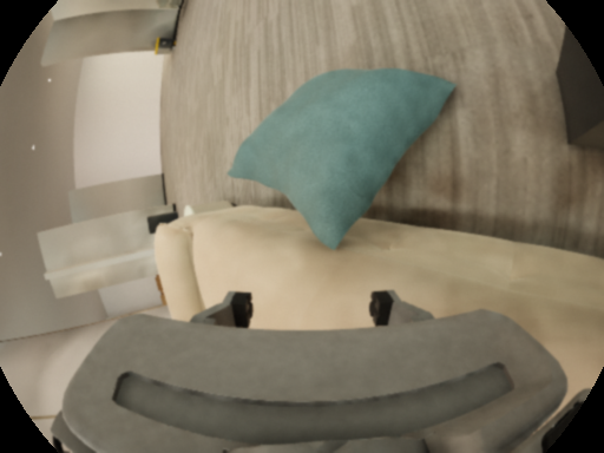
Point (322, 126) lies at a distance from the blue cushion at pixel (299, 139) of about 5 cm.
Of the blue cushion at pixel (299, 139) and point (345, 50), the shallower in depth is the blue cushion at pixel (299, 139).
The depth at point (270, 43) is 79 cm.
